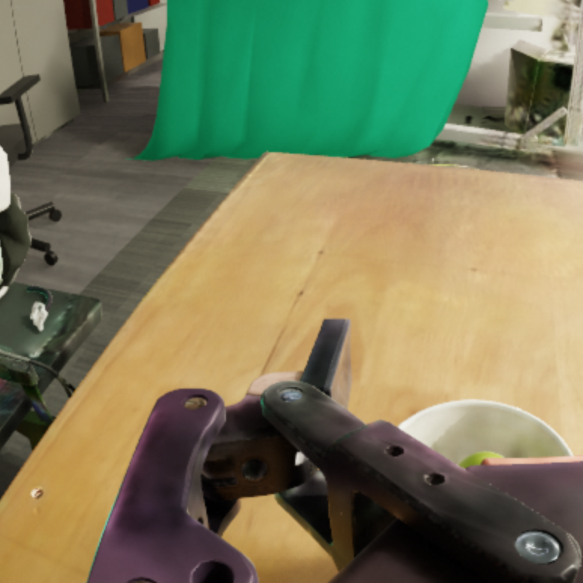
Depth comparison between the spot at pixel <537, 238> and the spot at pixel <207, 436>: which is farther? the spot at pixel <537, 238>
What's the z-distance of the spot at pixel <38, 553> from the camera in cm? around 32.6 centimetres
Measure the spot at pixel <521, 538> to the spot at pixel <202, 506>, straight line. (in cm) around 5.2 centimetres
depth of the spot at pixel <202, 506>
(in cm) around 9.3 centimetres
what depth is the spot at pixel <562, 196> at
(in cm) around 63.4 centimetres
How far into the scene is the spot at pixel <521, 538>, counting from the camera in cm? around 6.6 centimetres
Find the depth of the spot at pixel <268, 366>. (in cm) around 45.3 centimetres
